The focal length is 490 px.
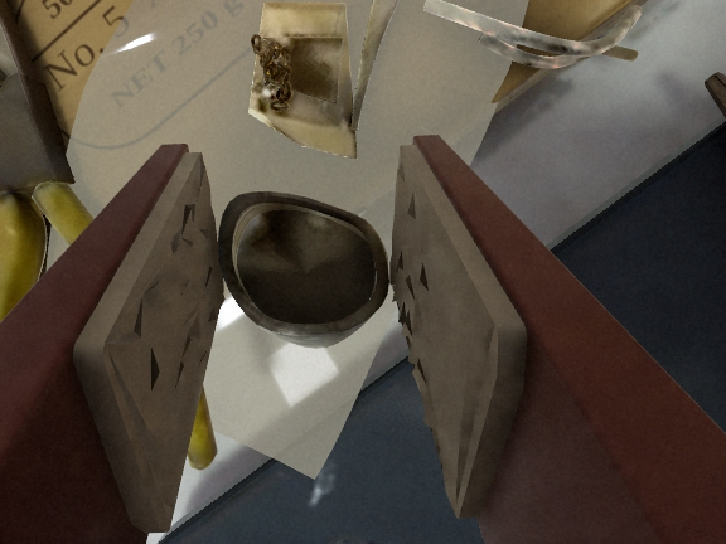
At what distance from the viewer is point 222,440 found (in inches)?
6.99

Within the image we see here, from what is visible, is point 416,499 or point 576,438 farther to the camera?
point 416,499

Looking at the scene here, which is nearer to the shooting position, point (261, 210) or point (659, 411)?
point (659, 411)

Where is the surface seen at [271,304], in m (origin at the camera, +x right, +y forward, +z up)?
(-0.015, 0.078, -0.005)

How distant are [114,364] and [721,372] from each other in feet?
0.50

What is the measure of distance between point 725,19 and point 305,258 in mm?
162

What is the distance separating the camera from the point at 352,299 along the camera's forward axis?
77 millimetres

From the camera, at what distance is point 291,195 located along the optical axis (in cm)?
6.5

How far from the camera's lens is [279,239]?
0.252 feet

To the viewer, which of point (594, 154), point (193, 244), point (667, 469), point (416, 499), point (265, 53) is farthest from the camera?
point (594, 154)

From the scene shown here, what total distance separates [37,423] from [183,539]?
147 millimetres

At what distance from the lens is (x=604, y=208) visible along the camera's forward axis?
136mm

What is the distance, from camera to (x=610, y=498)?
0.082ft

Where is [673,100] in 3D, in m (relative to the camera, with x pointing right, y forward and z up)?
(0.096, 0.161, 0.054)

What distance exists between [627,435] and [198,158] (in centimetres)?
5.3

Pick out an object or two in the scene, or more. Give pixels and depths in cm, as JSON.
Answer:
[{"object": "small dark cup", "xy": [300, 261], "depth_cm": 7.7}, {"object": "thin tapering strip", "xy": [378, 9], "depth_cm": 11.7}]

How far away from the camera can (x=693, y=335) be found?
136 millimetres

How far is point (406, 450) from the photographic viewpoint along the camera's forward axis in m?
0.14
